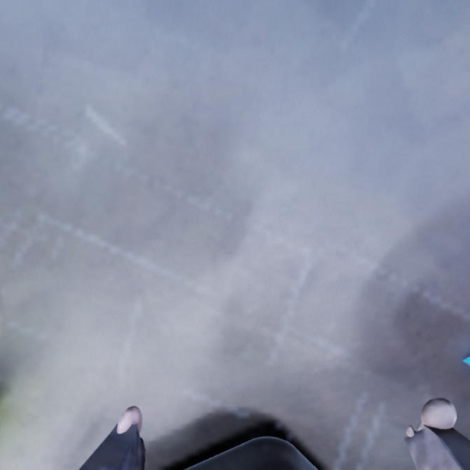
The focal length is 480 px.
**How far does the hand have to reach forward to get level with the point at (193, 298) (cm)?**
8.0

**How far does the hand have to reach forward to get level with the point at (433, 394) (cm)?**
8.0

**How far does the hand have to reach forward to get level with the point at (197, 223) (cm)?**
8.0

**The point at (197, 223): lateral and vertical shift needed to align the TCP (cm)? Use signs: + is right and down.**
-2.1, -0.7

**Lateral offset, tool tip to the point at (433, 394) (cm)? Use signs: + is right.**
8.7

**Is the point at (193, 298) positioned to the left or right of the gripper in this frame?**
left

